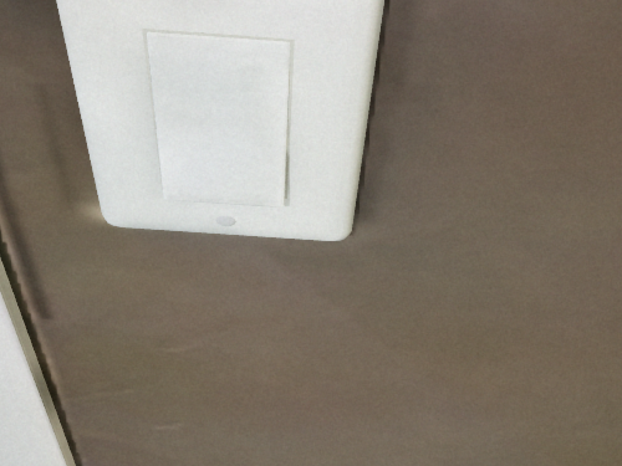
**Question:** Point (584, 408) and point (123, 235): which is further from the camera?
**Answer:** point (584, 408)

**Question:** Of point (595, 285) and point (46, 35), is the latter farther from the camera? Answer yes or no.
**Answer:** no

**Question:** How far off is point (148, 333) from whoever took this picture, in mm?
**Answer:** 424 mm

